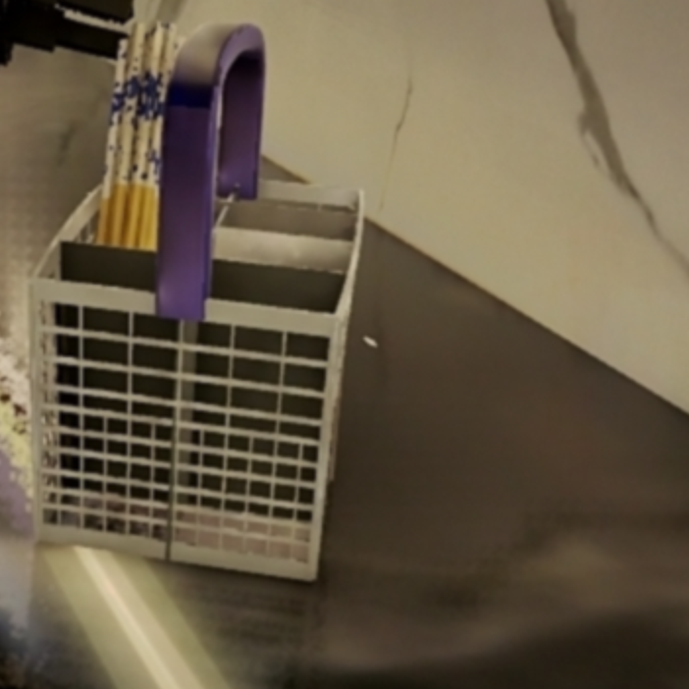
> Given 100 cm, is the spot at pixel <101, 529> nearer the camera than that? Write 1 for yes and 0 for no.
1
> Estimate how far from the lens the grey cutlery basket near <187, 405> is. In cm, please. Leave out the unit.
63.4
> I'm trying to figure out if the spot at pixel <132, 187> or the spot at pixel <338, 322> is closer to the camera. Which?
spot at pixel <338, 322>
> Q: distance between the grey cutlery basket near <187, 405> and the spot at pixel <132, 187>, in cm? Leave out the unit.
16.3
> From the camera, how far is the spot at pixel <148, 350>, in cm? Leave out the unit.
68.8
